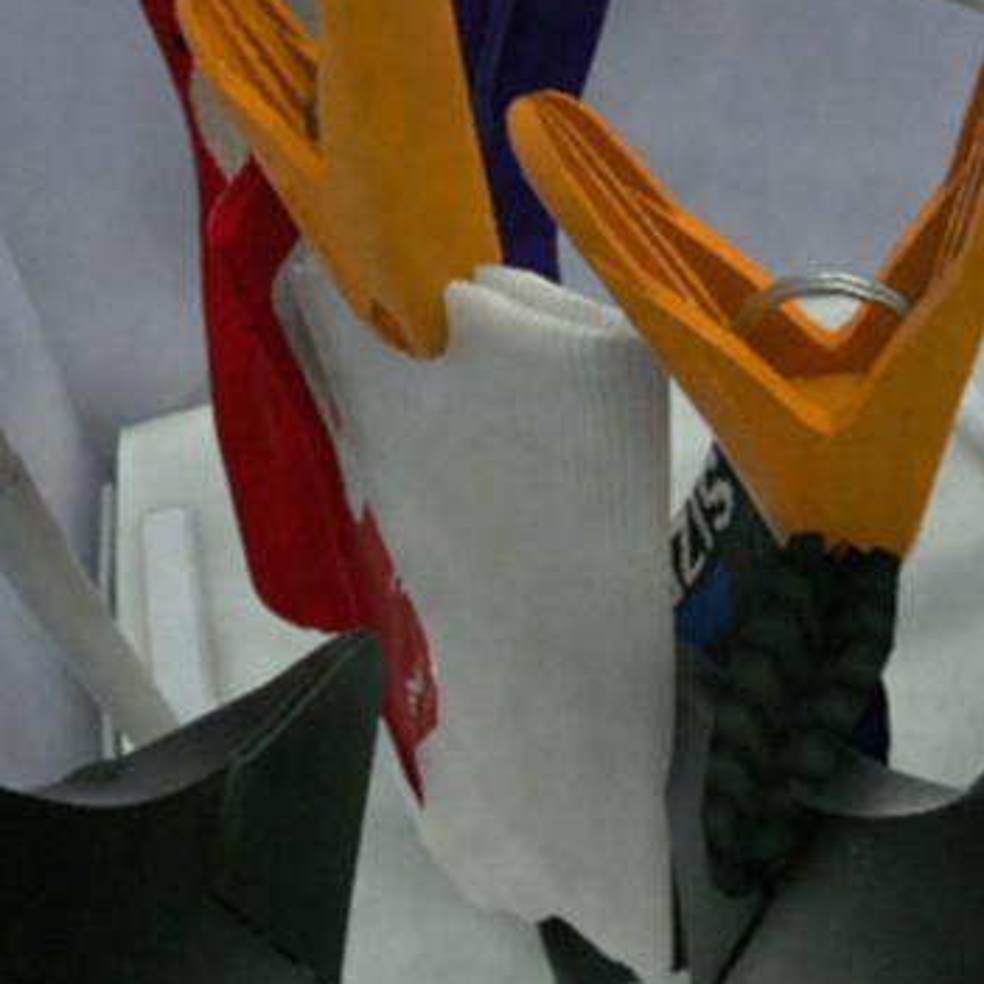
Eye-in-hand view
### gripper to pixel [315, 133]: go left or go right?
A) left
B) right
A

### How far ahead of the fingertips, in the direction they point, is pixel [469, 189]?
0.9 centimeters

### how far in front of the tool tip is pixel [315, 133], along the approach
1.9 centimeters

